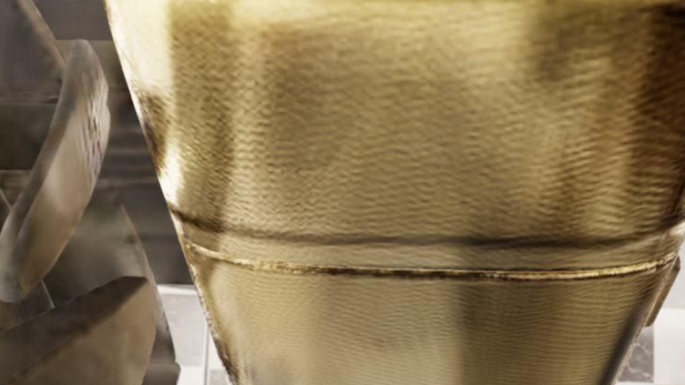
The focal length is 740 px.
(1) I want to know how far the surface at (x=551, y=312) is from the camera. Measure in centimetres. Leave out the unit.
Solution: 9.8
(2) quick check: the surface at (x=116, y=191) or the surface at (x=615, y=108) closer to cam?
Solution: surface at (x=615, y=108)
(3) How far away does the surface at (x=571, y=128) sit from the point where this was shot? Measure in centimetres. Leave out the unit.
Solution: 7.4
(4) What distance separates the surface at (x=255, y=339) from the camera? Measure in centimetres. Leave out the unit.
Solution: 10.8
